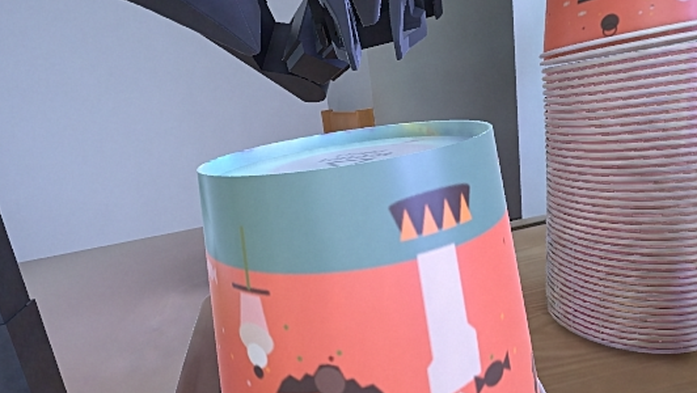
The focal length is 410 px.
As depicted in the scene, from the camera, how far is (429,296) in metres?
0.133

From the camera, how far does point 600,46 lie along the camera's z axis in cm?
37.6

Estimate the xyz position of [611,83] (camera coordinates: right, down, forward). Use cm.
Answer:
(23.2, -10.2, 38.0)

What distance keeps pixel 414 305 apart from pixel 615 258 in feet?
1.225

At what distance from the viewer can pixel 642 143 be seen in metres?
0.377

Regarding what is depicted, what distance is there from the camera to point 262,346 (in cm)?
14.1

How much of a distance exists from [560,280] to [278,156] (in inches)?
15.09

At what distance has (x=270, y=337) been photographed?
0.138 metres

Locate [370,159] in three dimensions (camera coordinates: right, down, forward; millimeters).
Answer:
(8, -16, 179)

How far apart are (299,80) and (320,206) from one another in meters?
0.538

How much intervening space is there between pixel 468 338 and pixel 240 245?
3.29 inches

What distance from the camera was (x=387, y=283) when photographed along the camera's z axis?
0.422 ft

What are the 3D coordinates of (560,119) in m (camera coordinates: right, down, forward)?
(0.215, -0.079, 0.434)

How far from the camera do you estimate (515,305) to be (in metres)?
0.161

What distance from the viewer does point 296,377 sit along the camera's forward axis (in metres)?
0.137

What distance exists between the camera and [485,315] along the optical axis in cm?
14.4
